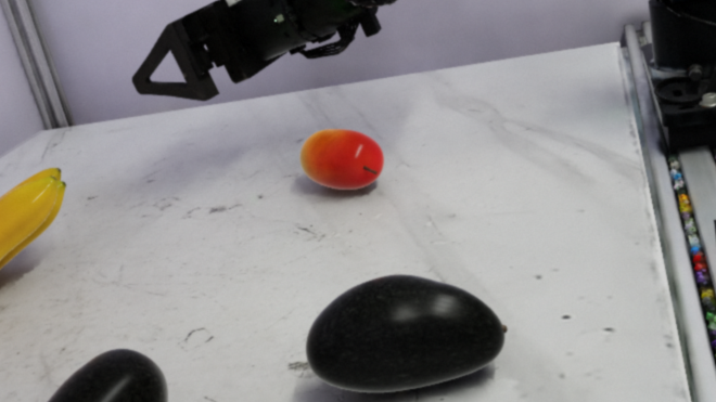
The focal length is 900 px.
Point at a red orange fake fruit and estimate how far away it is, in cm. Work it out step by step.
Pixel: (325, 164)
Endpoints: (341, 128), (341, 189)
Size in pixels = 189 - 128 = 61 px
True size ~ 4.6 cm
Depth = focal length * true size / size in pixels = 900 * 4.6 / 61 = 67.9 cm
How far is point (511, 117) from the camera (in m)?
0.785
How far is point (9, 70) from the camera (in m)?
1.140
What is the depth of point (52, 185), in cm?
65.1
